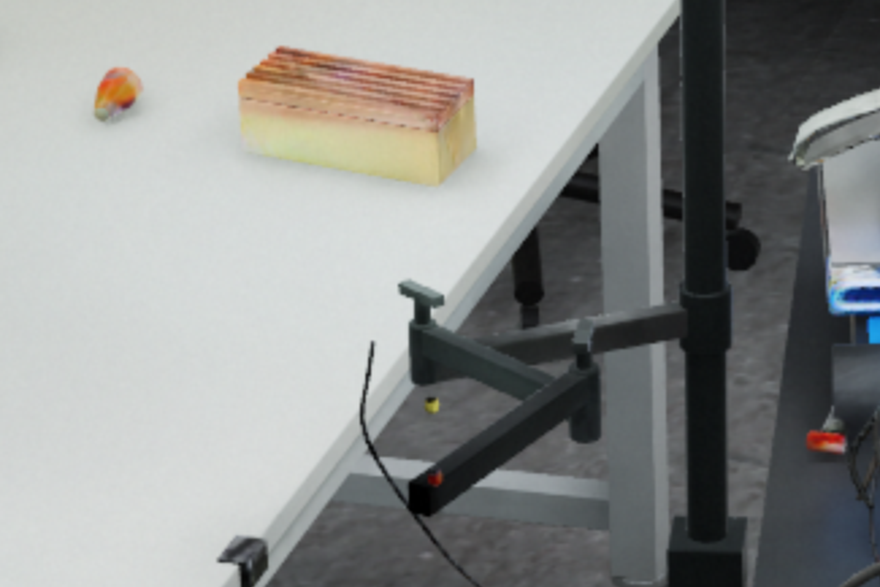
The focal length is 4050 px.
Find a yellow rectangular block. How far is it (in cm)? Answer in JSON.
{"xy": [361, 150], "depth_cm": 386.2}
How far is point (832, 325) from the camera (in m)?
3.591
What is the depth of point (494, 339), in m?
3.075
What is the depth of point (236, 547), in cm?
317.1
